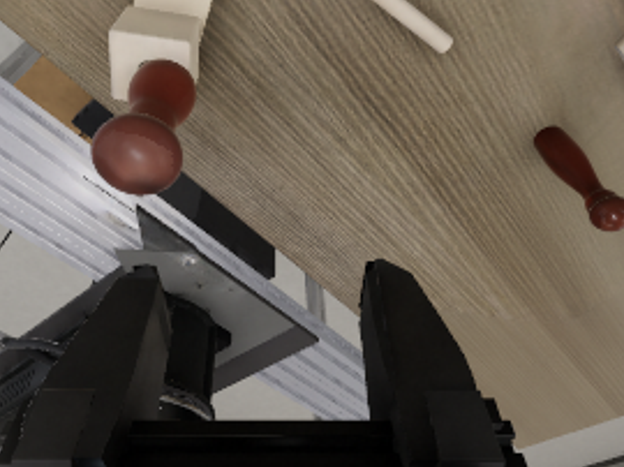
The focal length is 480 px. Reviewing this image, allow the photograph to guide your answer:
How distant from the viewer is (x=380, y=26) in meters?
0.226

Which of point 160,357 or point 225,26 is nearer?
point 160,357

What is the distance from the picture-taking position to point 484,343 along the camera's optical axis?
16.48 inches

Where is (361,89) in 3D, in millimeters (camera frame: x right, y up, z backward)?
(25, 79, -249)

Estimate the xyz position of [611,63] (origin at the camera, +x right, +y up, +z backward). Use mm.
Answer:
(152, 90, -248)

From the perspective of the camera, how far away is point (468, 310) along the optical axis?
387 mm

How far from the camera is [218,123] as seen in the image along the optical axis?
0.258 metres

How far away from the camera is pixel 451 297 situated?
374mm

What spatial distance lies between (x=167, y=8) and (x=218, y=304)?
222mm

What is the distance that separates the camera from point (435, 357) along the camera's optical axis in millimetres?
103

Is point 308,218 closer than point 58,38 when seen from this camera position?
No

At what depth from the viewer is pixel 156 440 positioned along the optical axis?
0.322ft

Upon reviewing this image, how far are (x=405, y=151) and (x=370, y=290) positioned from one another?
6.98 inches

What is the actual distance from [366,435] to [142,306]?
5.6cm

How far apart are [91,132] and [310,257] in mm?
659

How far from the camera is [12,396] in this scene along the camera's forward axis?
1.168ft

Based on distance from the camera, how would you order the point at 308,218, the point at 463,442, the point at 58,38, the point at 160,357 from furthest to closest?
1. the point at 308,218
2. the point at 58,38
3. the point at 160,357
4. the point at 463,442
